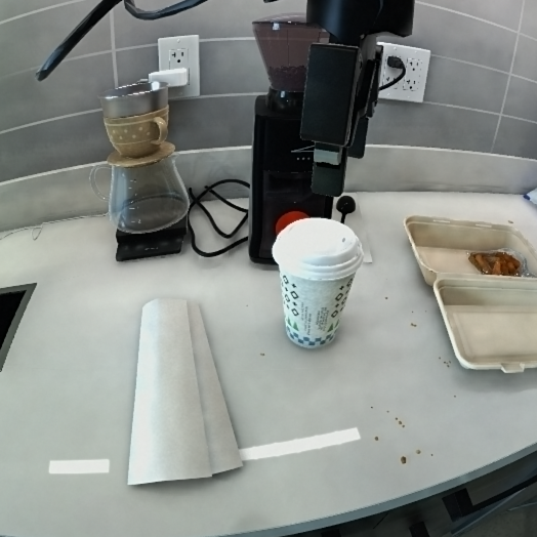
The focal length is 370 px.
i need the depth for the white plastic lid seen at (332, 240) About 36.2 cm.
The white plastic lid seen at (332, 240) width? About 8.8 cm.
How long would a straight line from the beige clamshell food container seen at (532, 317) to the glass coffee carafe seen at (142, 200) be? About 60.1 cm.
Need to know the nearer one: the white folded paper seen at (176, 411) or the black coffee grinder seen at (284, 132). The white folded paper.
